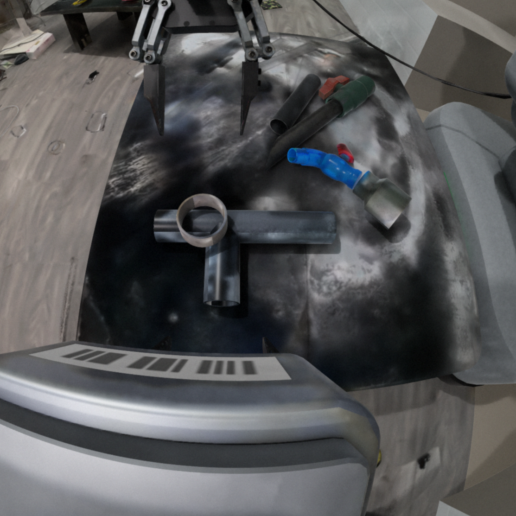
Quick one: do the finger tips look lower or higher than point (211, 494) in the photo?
higher
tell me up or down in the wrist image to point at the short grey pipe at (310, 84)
up
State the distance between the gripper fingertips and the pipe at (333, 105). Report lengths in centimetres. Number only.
32.4
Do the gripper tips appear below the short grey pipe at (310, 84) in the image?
yes
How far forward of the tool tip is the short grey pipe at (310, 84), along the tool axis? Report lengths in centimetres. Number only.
25.0
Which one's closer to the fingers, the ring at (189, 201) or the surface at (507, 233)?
ring at (189, 201)
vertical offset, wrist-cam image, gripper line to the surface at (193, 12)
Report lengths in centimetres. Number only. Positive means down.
-22.2
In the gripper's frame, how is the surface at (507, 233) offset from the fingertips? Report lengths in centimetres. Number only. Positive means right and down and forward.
[42.4, -3.3, 14.4]
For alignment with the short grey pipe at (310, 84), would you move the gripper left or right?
right
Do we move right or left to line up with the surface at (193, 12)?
left
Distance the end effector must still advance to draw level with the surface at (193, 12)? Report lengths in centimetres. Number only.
5.5
